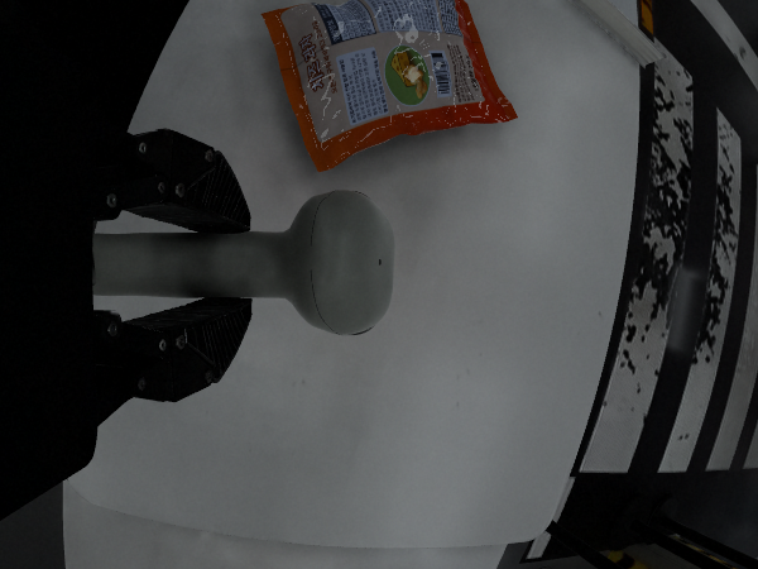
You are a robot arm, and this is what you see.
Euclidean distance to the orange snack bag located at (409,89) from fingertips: 23.8 cm
